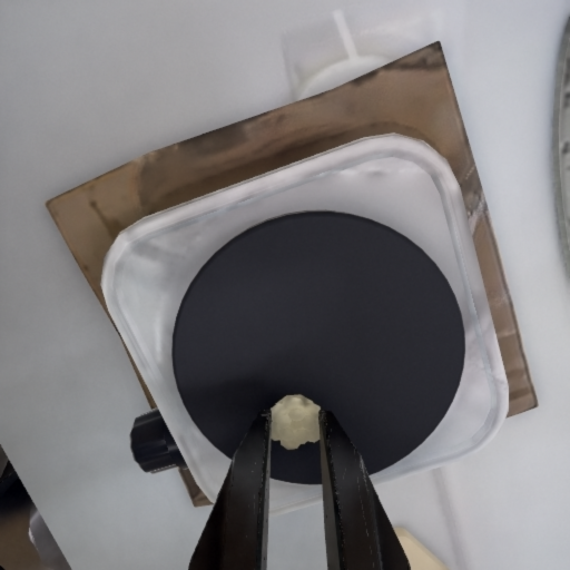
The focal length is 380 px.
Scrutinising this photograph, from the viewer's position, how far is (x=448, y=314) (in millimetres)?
130

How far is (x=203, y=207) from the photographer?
0.131 meters

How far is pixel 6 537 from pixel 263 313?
304 millimetres

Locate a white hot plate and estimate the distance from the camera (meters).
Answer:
(321, 236), 0.124 meters

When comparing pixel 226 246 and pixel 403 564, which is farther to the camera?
pixel 226 246

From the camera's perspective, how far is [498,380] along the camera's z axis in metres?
0.147

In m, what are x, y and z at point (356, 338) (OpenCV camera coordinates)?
(0.025, 0.019, 0.132)

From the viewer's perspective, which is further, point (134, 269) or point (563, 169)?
point (563, 169)

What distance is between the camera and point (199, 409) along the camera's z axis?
0.139m

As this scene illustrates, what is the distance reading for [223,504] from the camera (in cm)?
9.1

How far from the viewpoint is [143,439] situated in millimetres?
161

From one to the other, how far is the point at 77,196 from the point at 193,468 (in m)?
0.133

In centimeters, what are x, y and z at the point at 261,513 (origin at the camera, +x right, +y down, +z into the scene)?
(-0.5, 5.1, 8.5)

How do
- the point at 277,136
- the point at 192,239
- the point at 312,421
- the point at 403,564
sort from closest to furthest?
the point at 403,564
the point at 312,421
the point at 192,239
the point at 277,136

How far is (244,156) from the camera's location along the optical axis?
17.3 cm

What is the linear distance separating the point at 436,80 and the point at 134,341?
167mm

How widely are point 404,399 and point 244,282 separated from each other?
72 millimetres

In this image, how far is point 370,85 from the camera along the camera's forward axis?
166mm
